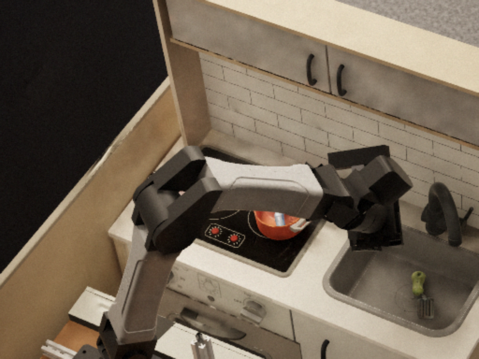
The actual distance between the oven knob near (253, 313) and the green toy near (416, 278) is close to 0.3 metres.
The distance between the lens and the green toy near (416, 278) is 2.7 metres.
